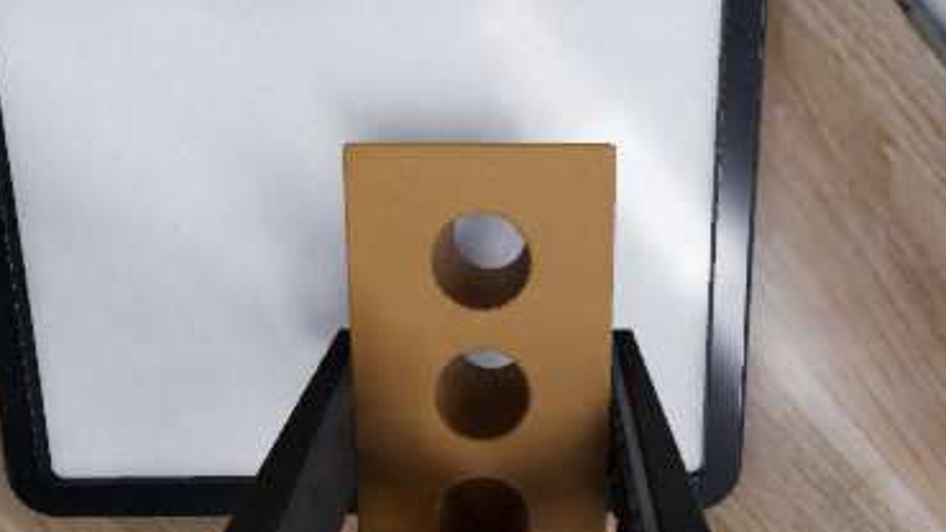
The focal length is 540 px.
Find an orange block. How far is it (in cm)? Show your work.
Pixel: (461, 469)
Edges: (352, 379), (611, 379)
Span in pixels = 611 - 352 = 259 px
Real span ≈ 5.2 cm
Depth = focal length · real span / span in pixels = 540 · 5.2 / 259 = 10.8 cm
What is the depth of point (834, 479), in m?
0.218
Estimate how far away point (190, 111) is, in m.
0.191
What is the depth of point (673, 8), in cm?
18.5
